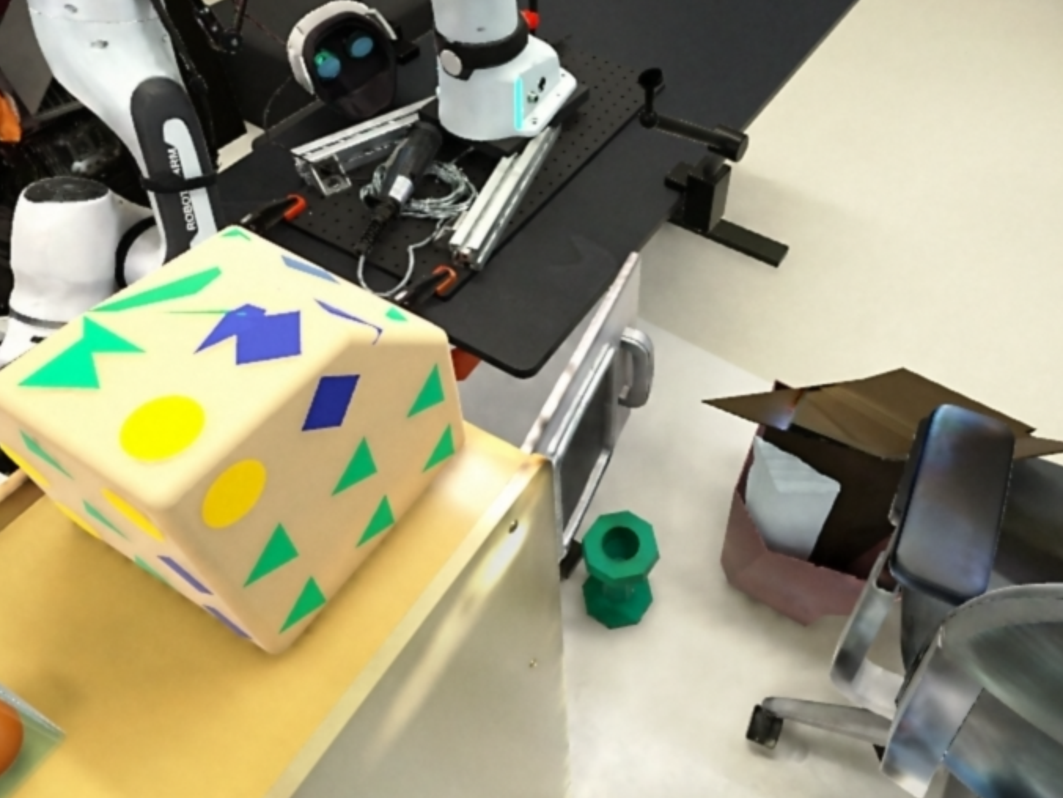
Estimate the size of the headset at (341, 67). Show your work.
True size: about 15.9 cm
Edge pixels: (314, 95), (386, 22)
Size in pixels = sqrt((386 - 314)^2 + (95 - 22)^2) = 103 px
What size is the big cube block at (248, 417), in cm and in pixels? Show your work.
True size: about 19.8 cm
Edge pixels: (110, 298), (384, 534)
Size in pixels = sqrt((384 - 110)^2 + (534 - 298)^2) = 362 px
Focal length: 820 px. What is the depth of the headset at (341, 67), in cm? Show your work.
Distance = focal length * true size / size in pixels = 820 * 15.9 / 103 = 126.6 cm
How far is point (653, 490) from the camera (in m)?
1.719
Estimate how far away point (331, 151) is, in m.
1.169
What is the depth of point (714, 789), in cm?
136.5
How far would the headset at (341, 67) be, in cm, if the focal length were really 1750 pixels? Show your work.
Distance = focal length * true size / size in pixels = 1750 * 15.9 / 103 = 270.1 cm
